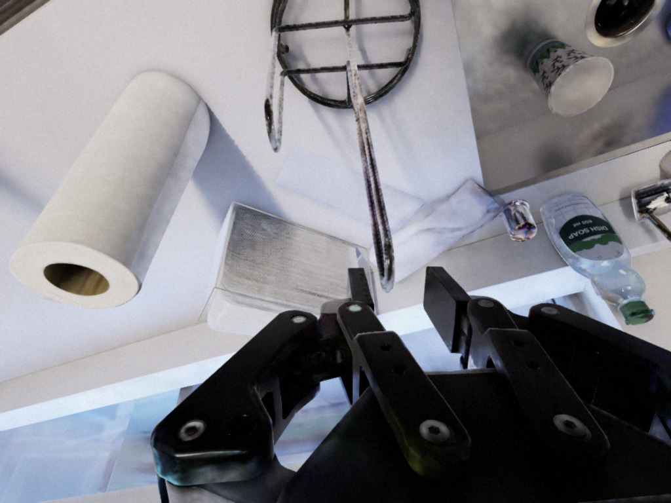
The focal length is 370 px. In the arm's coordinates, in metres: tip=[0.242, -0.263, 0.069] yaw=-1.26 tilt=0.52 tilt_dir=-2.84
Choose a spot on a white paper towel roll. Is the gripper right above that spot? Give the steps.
White paper towel roll: at (114, 217)
Going straight down, the gripper lands at: (387, 251)
Offset right in the image ≈ -0.193 m
Offset up in the image ≈ -0.065 m (as if seen from straight overhead; perspective puts the point's pixel above the landing spot)
Image right, in the arm's axes = (cos(yaw), sin(yaw)) = (cos(-1.26), sin(-1.26)) = (0.306, -0.952)
Image up, in the arm's axes = (-sin(yaw), cos(yaw)) = (0.952, 0.306)
Move = offset right × image right + offset up × image up = -0.193 × (0.306, -0.952) + (-0.065) × (0.952, 0.306) = (-0.121, 0.164) m
New position = tip + move = (0.242, -0.263) + (-0.121, 0.164) = (0.121, -0.099) m
Distance to move = √((-0.121)² + 0.164²) = 0.204 m
Lined up (within 0.02 m)? 0.204 ≥ 0.02, so no
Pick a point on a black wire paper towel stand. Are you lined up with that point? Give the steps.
Black wire paper towel stand: at (353, 89)
Going straight down, the gripper lands at: (387, 251)
Offset right in the image ≈ 0.002 m
Offset up in the image ≈ -0.027 m (as if seen from straight overhead; perspective puts the point's pixel above the landing spot)
Image right, in the arm's axes = (cos(yaw), sin(yaw)) = (cos(-1.26), sin(-1.26)) = (0.306, -0.952)
Image up, in the arm's axes = (-sin(yaw), cos(yaw)) = (0.952, 0.306)
Move = offset right × image right + offset up × image up = 0.002 × (0.306, -0.952) + (-0.027) × (0.952, 0.306) = (-0.025, -0.010) m
New position = tip + move = (0.242, -0.263) + (-0.025, -0.010) = (0.217, -0.273) m
Distance to move = √((-0.025)² + (-0.010)²) = 0.027 m
Lined up (within 0.02 m)? 0.027 ≥ 0.02, so no
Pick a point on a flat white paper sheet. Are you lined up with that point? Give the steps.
Flat white paper sheet: at (339, 195)
Going straight down, the gripper lands at: (387, 251)
Offset right in the image ≈ -0.001 m
Offset up in the image ≈ -0.252 m (as if seen from straight overhead; perspective puts the point's pixel above the landing spot)
Image right, in the arm's axes = (cos(yaw), sin(yaw)) = (cos(-1.26), sin(-1.26)) = (0.306, -0.952)
Image up, in the arm's axes = (-sin(yaw), cos(yaw)) = (0.952, 0.306)
Move = offset right × image right + offset up × image up = -0.001 × (0.306, -0.952) + (-0.252) × (0.952, 0.306) = (-0.240, -0.076) m
New position = tip + move = (0.242, -0.263) + (-0.240, -0.076) = (0.002, -0.339) m
Distance to move = √((-0.240)² + (-0.076)²) = 0.252 m
Lined up (within 0.02 m)? 0.252 ≥ 0.02, so no
